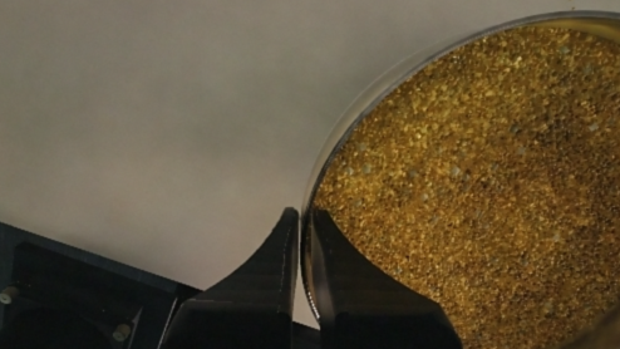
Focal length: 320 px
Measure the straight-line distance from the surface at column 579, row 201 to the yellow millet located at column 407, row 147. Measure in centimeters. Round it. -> 7 centimeters
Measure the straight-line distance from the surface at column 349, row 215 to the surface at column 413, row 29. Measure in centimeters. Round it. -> 13 centimeters
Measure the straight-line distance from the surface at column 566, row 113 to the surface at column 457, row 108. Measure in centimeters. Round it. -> 4 centimeters
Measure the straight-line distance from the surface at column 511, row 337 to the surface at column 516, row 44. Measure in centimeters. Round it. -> 12 centimeters
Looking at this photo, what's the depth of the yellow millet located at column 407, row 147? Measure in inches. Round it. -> 4 inches
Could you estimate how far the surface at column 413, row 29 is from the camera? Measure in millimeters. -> 189 millimeters
